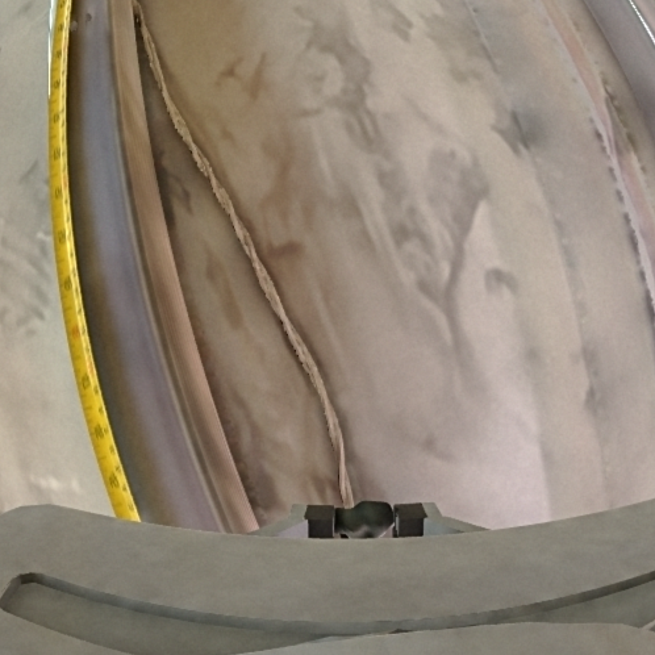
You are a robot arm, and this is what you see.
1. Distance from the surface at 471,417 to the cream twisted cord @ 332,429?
Looks like 90 millimeters.
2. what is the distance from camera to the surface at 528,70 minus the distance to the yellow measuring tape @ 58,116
About 68 millimeters.
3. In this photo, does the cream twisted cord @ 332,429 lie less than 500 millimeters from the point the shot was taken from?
Yes.
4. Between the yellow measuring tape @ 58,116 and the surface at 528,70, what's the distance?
It's about 329 millimeters.
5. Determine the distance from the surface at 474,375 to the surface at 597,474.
roughly 129 millimeters
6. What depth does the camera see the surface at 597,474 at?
The camera is 272 millimeters from the surface at 597,474.
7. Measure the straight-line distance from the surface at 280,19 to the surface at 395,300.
Around 229 millimeters, point to point.
